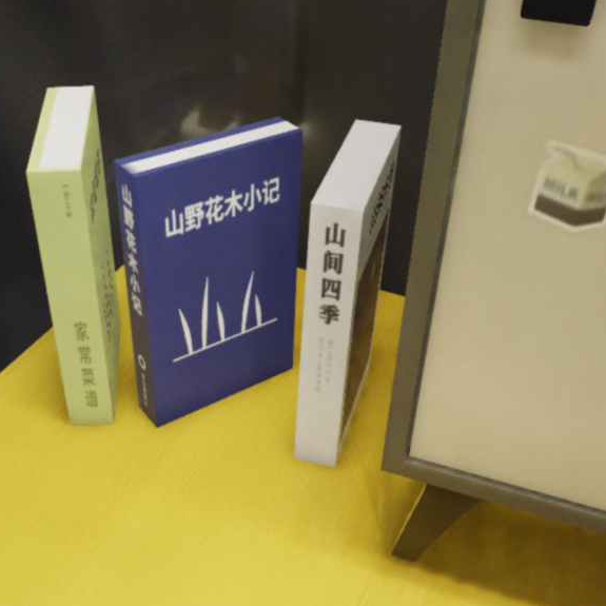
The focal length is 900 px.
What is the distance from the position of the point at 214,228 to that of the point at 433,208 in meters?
0.276

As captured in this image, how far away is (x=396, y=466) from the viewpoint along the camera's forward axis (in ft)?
2.045

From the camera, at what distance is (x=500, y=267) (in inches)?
20.28

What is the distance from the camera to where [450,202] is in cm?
51.9

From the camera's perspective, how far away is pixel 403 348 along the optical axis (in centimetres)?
56.5

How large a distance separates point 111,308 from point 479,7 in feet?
1.643

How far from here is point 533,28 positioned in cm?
44.0

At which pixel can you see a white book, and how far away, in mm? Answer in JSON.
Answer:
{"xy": [354, 297], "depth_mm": 680}

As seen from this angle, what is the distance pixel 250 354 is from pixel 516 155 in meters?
0.420

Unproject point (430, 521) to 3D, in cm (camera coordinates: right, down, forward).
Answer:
(9.5, 16.4, 66.9)

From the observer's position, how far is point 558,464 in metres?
0.579

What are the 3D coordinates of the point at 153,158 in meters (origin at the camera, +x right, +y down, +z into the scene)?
(-0.116, -0.111, 0.694)

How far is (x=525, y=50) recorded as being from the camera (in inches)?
17.57

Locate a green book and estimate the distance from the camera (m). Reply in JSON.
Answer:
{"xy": [82, 231], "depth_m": 0.694}

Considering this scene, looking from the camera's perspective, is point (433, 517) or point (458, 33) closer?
point (458, 33)

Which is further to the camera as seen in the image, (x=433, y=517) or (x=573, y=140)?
(x=433, y=517)

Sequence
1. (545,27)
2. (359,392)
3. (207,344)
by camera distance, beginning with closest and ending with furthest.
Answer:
(545,27) < (207,344) < (359,392)

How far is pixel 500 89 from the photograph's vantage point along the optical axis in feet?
1.511

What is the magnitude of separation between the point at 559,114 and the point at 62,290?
425 millimetres

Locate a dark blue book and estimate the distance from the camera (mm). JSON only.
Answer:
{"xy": [192, 266], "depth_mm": 745}
